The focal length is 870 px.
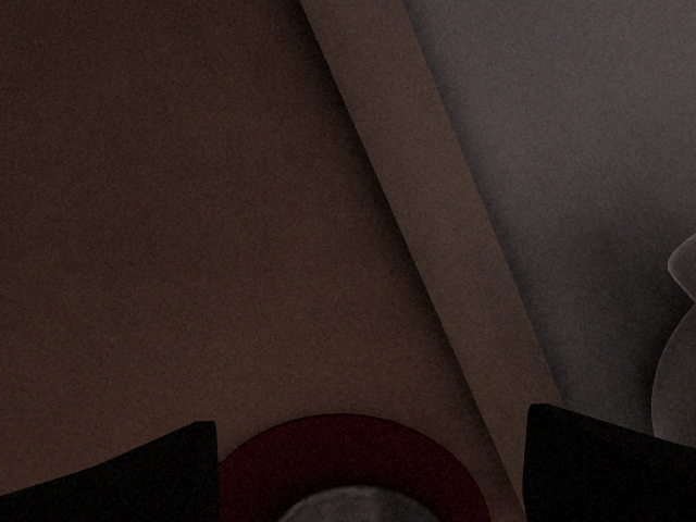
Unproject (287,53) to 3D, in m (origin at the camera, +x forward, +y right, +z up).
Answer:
(0.211, -0.015, 0.050)

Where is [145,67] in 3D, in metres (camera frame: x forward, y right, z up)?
(0.212, -0.050, 0.047)

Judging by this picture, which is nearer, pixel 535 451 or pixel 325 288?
pixel 535 451

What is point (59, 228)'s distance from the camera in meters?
0.23

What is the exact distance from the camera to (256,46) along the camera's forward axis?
21.0 cm

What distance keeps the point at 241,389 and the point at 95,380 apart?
41 millimetres

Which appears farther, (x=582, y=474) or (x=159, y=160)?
(x=159, y=160)

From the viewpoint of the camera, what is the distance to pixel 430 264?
213 millimetres

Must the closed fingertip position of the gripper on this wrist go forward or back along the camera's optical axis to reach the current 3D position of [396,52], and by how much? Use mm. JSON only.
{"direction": "forward", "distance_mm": 76}

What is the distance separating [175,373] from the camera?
0.789ft

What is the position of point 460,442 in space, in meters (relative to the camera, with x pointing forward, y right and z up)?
(0.247, 0.032, -0.051)

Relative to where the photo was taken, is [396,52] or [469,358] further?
[469,358]

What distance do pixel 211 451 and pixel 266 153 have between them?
0.384 feet

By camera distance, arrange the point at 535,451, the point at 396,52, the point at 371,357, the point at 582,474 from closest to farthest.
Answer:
the point at 582,474 < the point at 535,451 < the point at 396,52 < the point at 371,357

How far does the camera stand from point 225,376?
24.1 cm

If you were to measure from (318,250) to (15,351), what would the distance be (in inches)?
3.50

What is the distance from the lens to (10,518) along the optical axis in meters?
0.07

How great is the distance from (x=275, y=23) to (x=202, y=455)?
0.13m

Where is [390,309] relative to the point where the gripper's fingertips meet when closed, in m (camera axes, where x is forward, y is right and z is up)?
(0.113, 0.008, 0.014)

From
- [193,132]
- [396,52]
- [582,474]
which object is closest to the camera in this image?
[582,474]

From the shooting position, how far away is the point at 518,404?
22.6cm

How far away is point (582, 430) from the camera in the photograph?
9.3 cm

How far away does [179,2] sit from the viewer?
0.21 metres

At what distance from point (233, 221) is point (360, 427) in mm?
68

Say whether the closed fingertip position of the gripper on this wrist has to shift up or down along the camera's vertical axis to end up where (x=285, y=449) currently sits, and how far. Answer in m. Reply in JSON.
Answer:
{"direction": "down", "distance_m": 0.026}

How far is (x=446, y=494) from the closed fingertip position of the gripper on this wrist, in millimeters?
139

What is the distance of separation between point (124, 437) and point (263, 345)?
50 mm
